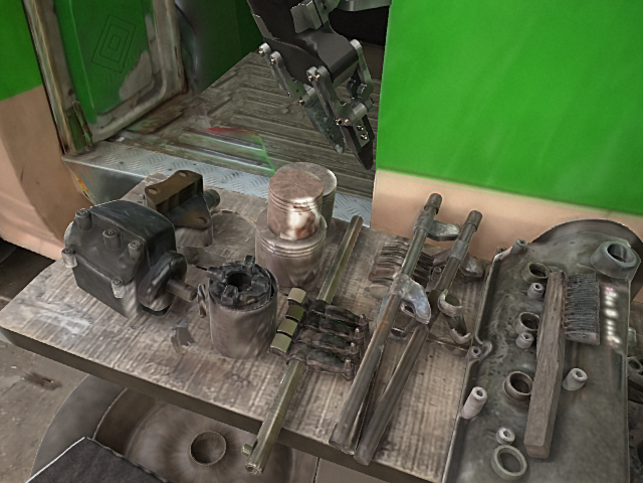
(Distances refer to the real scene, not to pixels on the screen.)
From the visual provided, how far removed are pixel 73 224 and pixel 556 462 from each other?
0.45 meters

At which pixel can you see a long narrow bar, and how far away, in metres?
(562, 296), 0.489 metres

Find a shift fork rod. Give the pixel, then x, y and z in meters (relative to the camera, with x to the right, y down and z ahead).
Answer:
(394,390), at (0.065, 0.133, 0.448)

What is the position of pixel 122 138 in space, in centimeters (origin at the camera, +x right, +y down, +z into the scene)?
(-39.9, -20.6, 100.8)

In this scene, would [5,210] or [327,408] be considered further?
[5,210]

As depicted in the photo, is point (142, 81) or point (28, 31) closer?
point (28, 31)

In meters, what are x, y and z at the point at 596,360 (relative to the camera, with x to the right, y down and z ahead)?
(0.244, 0.106, 0.448)

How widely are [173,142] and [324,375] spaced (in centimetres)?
69.8

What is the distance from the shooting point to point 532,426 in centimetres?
40.5

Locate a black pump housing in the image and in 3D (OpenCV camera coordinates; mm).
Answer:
(120,244), at (-176, 2, 440)

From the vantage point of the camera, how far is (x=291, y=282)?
55.3 centimetres

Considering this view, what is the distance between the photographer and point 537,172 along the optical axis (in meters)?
0.56

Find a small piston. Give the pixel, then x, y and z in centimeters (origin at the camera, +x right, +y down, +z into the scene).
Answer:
(287,204), at (-3.3, -3.6, 49.7)

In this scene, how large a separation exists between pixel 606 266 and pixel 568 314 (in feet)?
0.24

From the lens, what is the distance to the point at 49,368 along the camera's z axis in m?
1.09

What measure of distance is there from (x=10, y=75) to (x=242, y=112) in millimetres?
473

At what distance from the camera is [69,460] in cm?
74.4

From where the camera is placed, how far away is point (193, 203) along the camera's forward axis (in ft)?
1.79

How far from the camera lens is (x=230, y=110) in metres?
1.14

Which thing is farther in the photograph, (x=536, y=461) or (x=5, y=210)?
(x=5, y=210)

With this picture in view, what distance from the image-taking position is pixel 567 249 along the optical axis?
1.826ft
